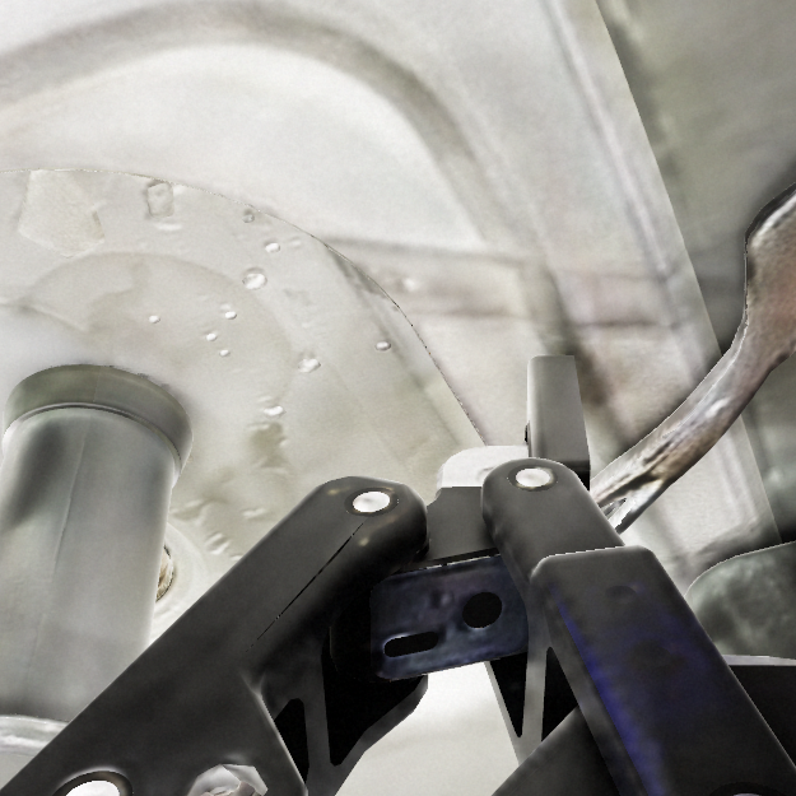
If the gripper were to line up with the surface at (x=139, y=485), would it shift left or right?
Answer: left
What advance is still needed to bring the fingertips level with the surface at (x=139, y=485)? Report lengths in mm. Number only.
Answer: 133
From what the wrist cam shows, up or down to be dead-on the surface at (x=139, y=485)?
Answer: down
